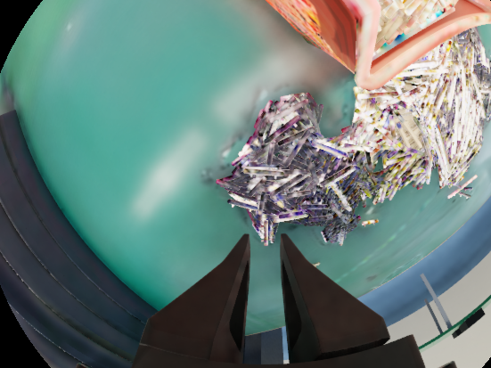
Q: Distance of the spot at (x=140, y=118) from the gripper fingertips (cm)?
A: 10 cm in a straight line.
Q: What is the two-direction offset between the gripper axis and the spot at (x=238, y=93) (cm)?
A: Shift 1 cm left and 8 cm up.
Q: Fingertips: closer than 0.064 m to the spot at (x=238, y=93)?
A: no
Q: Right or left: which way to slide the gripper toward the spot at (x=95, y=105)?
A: Left for the spot at (x=95, y=105).
